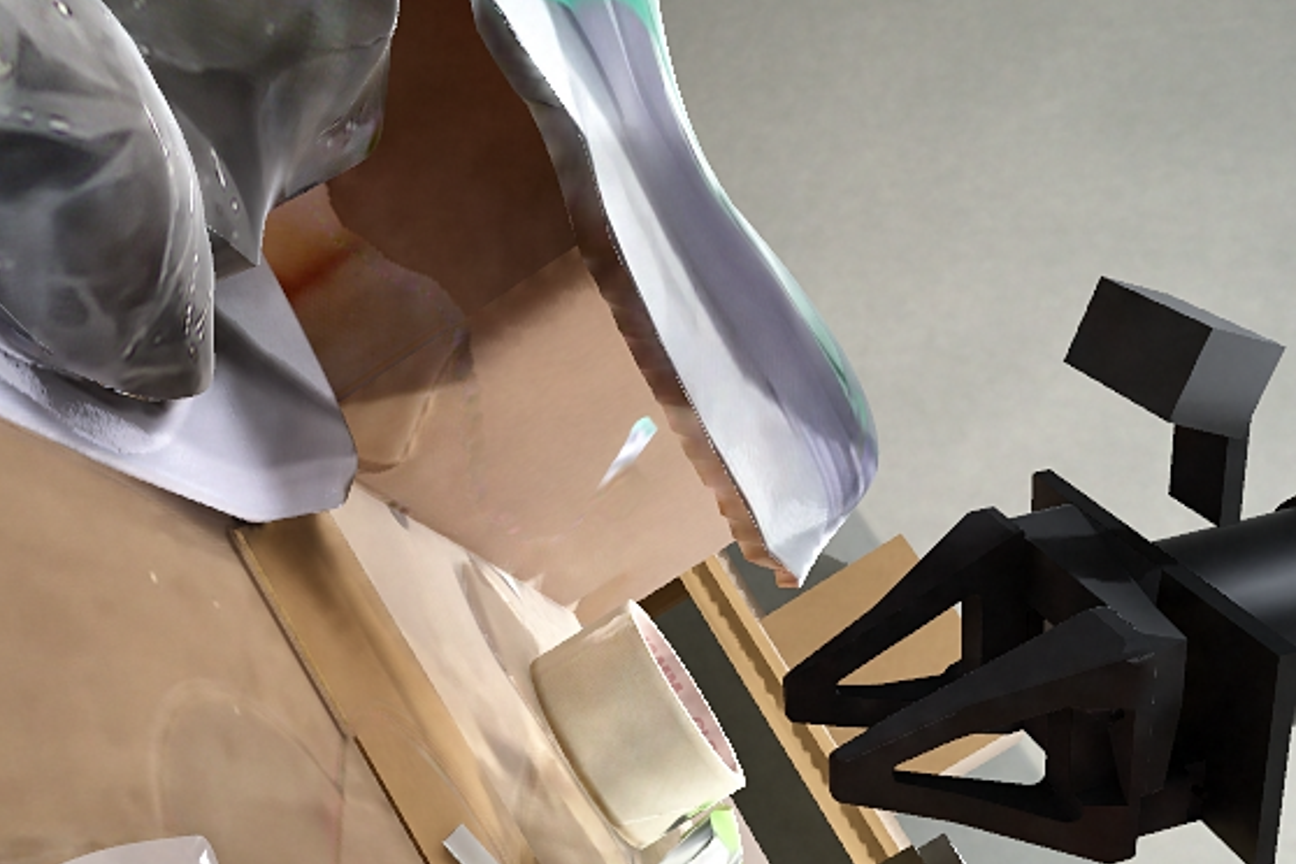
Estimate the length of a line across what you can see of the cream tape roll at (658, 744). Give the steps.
True span ~ 8.7 cm
Edge pixels: (576, 634), (691, 819)
Span in pixels = sqrt((691 - 576)**2 + (819 - 634)**2) = 218 px
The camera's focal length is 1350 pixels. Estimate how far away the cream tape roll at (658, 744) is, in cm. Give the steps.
Depth = focal length * true span / span in pixels = 1350 * 8.7 / 218 = 53.9 cm
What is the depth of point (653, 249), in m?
0.34
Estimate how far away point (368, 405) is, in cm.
43.8
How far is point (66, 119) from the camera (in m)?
0.24
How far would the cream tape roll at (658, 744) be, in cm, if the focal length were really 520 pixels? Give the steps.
Depth = focal length * true span / span in pixels = 520 * 8.7 / 218 = 20.8 cm
